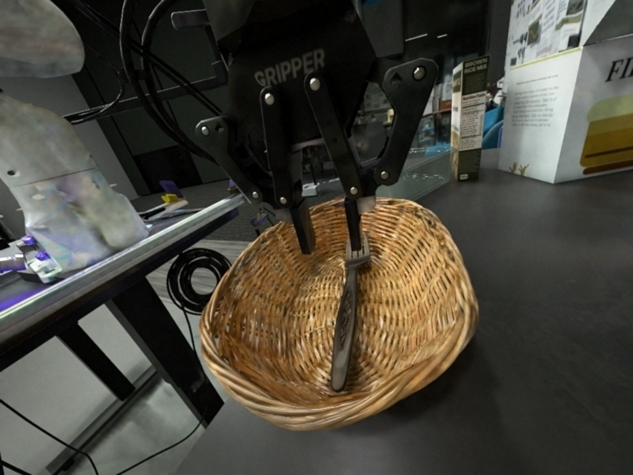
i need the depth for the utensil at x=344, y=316 164mm
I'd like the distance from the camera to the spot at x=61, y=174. 349mm
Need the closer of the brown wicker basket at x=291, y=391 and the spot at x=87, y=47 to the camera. the brown wicker basket at x=291, y=391
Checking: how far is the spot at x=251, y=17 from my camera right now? 95mm
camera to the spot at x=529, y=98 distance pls 339mm
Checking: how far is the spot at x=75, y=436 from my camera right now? 1051mm
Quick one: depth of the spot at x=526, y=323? 152mm
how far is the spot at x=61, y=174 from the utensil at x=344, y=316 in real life 462mm
